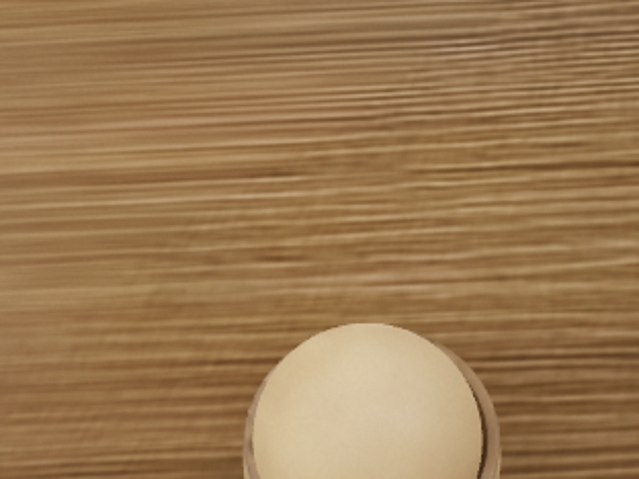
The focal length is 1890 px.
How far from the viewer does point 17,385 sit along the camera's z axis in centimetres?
41.7

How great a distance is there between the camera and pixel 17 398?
0.415m

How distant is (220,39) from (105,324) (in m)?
0.082

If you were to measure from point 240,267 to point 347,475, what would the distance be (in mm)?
113

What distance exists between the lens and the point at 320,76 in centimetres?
45.6

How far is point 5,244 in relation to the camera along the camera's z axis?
43.5 cm

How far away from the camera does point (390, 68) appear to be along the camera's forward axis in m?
0.457

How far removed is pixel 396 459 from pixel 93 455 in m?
0.104

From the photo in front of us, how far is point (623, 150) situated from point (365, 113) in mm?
61

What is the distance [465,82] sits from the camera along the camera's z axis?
454mm

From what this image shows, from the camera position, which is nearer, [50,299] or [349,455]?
[349,455]

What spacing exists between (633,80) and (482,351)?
3.22 inches

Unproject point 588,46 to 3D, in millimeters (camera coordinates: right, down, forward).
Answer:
(65, -47, 459)

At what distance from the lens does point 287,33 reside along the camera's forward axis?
18.23 inches

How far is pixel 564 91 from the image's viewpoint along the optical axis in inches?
17.81

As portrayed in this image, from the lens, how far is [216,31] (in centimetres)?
46.4

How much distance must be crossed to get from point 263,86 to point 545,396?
10.4 cm

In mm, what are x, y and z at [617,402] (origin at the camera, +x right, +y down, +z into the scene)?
(65, 35, 411)

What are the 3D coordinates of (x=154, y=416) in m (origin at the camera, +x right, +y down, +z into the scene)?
(-0.036, 0.039, 0.412)
